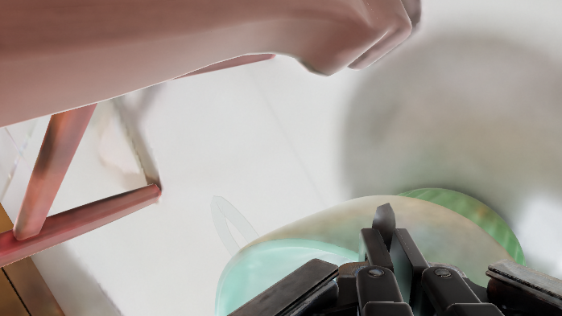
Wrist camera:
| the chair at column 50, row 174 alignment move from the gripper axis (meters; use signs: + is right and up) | [-0.301, -0.037] |
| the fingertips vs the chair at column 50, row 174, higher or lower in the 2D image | lower |
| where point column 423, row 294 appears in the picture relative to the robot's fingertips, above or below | below |
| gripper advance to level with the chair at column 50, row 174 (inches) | 10.2 |
